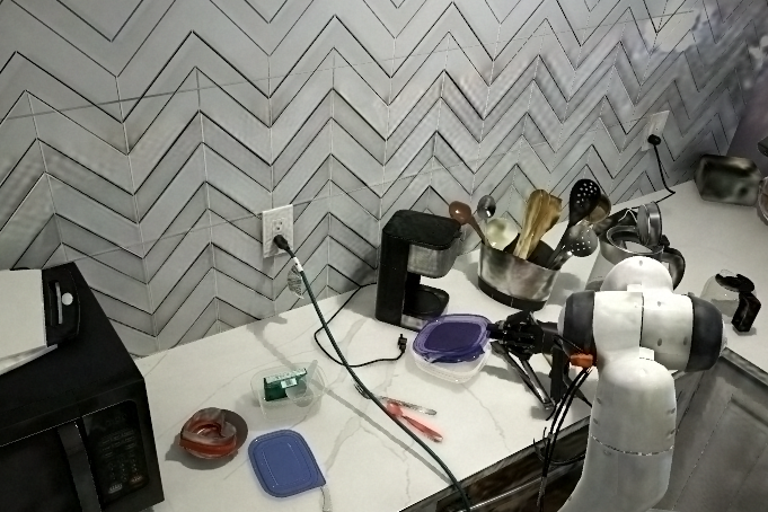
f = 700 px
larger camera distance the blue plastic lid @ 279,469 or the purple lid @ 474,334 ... The purple lid.
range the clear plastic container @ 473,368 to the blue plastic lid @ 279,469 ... 1.7 ft.
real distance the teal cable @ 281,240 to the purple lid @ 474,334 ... 1.6 ft.
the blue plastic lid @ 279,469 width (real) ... 0.4 ft.
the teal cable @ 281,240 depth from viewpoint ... 5.2 ft.
